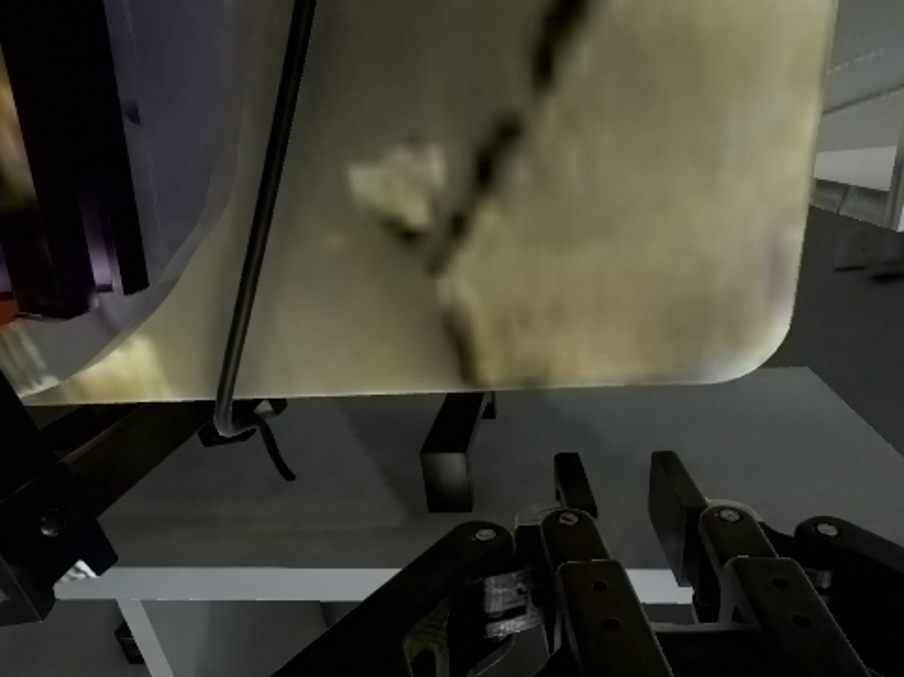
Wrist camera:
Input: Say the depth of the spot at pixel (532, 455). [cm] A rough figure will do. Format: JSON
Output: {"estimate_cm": 24}
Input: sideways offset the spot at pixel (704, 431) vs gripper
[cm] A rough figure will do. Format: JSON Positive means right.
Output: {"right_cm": 5}
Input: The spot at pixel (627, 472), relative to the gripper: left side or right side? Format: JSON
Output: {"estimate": "right"}
